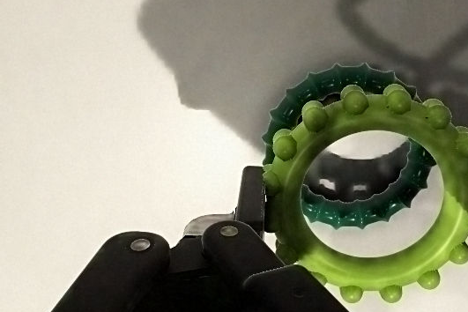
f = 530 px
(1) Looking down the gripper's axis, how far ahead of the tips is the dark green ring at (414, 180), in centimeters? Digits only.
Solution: 2.0
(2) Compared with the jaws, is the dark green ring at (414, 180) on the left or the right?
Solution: right
